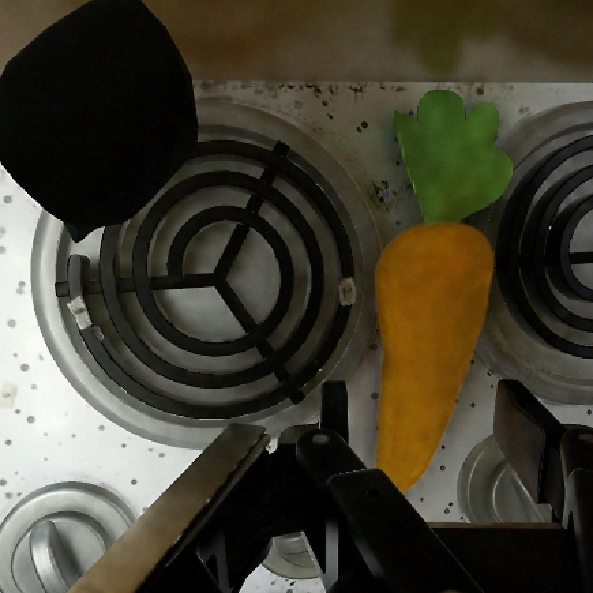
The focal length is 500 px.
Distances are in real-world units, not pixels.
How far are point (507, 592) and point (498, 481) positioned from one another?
0.489 feet

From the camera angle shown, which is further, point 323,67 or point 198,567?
point 323,67

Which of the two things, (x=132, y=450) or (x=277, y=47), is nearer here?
(x=277, y=47)

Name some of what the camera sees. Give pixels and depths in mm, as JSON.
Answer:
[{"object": "carrot plush", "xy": [428, 331], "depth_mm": 175}]

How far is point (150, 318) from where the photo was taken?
0.590 feet

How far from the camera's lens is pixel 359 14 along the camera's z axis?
0.506ft

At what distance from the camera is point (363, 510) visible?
8.7 cm

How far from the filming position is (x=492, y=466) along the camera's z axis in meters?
0.217

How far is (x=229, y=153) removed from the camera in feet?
0.599

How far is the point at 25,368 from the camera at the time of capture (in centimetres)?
19.2

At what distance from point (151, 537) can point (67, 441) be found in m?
0.130

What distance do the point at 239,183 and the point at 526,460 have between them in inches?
5.11

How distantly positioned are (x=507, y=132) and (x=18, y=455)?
238 mm

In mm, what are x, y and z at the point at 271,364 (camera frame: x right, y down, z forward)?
(-9, 25, 185)

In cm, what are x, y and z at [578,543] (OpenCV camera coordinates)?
(4.8, 4.2, 8.3)

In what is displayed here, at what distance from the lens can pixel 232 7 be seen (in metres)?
0.147

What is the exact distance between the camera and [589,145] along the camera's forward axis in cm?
20.4

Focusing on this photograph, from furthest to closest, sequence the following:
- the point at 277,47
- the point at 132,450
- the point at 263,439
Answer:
the point at 132,450, the point at 277,47, the point at 263,439
